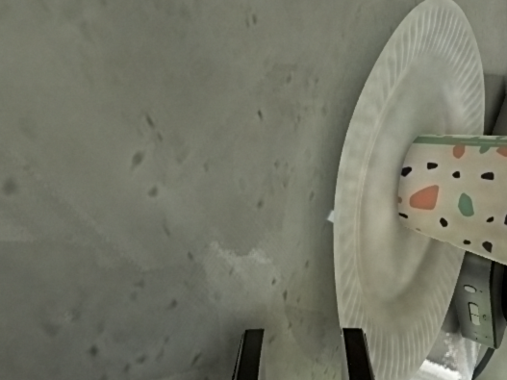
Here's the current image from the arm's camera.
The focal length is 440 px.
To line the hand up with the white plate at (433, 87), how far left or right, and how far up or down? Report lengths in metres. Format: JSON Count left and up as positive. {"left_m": -0.080, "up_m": 0.073}
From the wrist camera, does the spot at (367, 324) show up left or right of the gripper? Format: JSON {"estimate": "right"}
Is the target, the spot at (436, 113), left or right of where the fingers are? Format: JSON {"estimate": "right"}
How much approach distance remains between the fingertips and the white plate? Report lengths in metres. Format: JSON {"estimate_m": 0.154}
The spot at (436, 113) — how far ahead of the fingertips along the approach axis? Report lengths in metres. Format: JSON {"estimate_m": 0.161}
